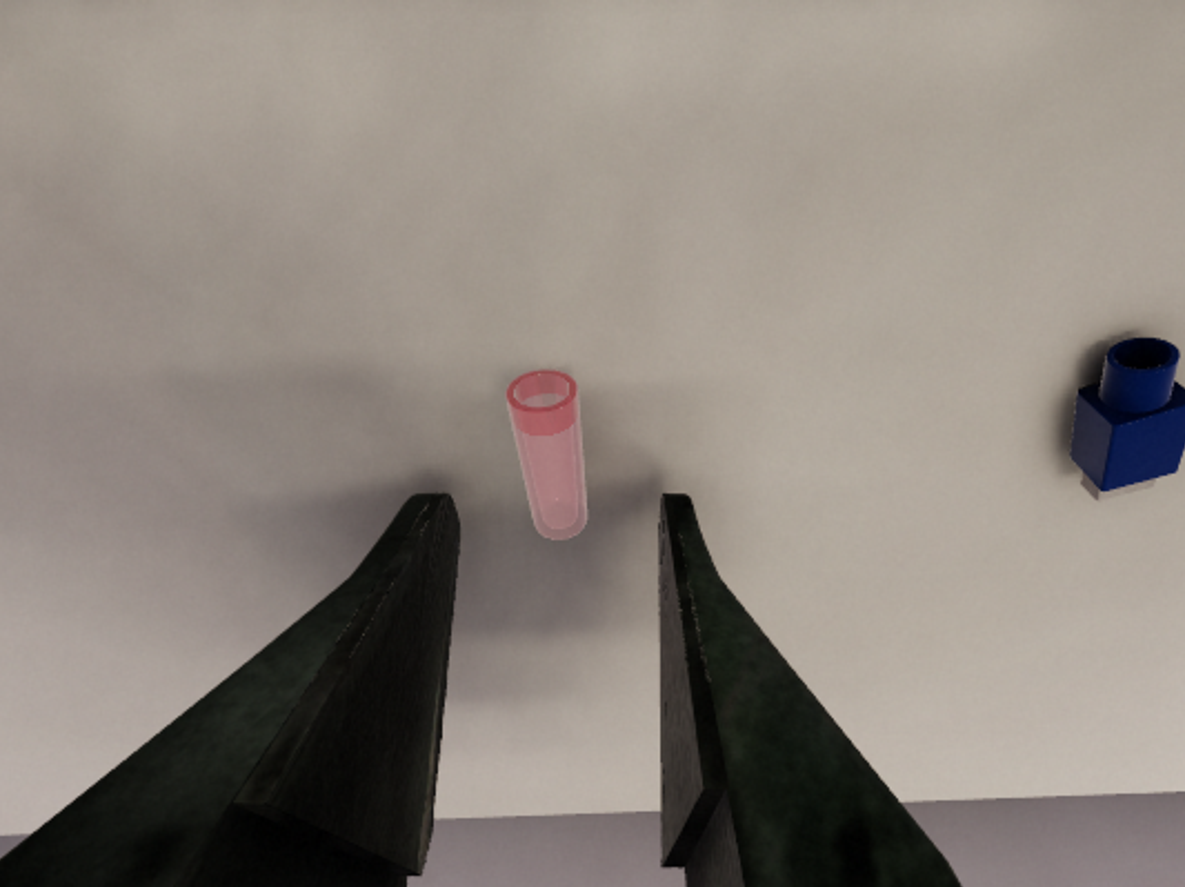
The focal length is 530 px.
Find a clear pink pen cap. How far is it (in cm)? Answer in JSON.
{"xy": [552, 454], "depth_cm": 10.3}
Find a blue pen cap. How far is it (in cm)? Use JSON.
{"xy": [1132, 396], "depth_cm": 9.9}
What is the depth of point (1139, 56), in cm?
7.2
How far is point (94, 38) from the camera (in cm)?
6.9
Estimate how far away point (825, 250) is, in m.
0.09
